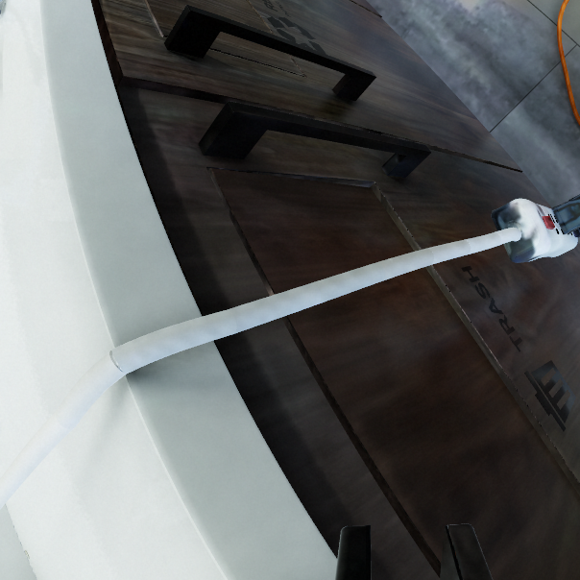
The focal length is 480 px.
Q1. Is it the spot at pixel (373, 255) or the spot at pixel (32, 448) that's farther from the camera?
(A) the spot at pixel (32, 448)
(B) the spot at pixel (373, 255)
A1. B

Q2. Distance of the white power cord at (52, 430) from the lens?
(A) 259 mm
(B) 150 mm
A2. B

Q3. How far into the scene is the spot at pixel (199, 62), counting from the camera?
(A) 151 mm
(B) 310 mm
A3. B

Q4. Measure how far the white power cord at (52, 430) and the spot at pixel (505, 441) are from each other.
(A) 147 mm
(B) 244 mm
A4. B

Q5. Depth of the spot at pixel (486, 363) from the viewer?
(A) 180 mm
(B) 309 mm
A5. B

